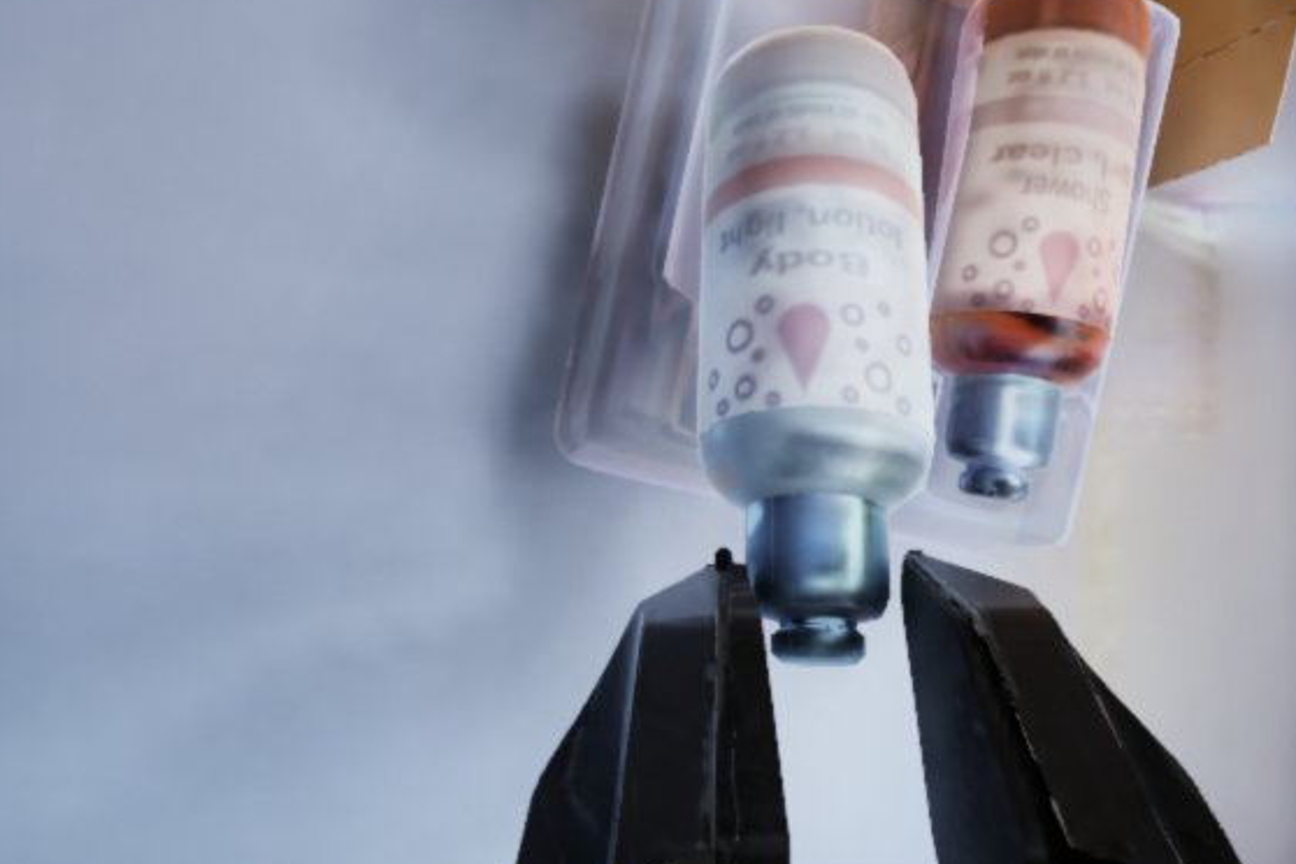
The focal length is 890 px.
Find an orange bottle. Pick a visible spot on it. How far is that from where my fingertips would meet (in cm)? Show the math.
Where the fingertips would meet: at (816, 573), depth ≈ 10.7 cm
Orange bottle: at (1060, 189), depth ≈ 12.7 cm
Forward = object depth - fingertip depth = 12.7 - 10.7 = 2.0 cm
Right of the fingertips ≈ 3.7 cm
Down from the fingertips ≈ -5.4 cm
Total distance = √(forward² + right² + down²) = √(2.0² + 3.7² + (-5.4)²) = 6.8 cm
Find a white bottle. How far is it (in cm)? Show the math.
Position in the image: (774, 284)
Opposite edges: (702, 269), (926, 269)
Apparent size = 926 - 702 = 224 px
Real size ≈ 2.7 cm
Depth = focal length · real size / apparent size = 890 · 2.7 / 224 = 10.7 cm
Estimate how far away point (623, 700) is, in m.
0.074
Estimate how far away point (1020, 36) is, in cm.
12.9
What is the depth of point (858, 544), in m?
0.099
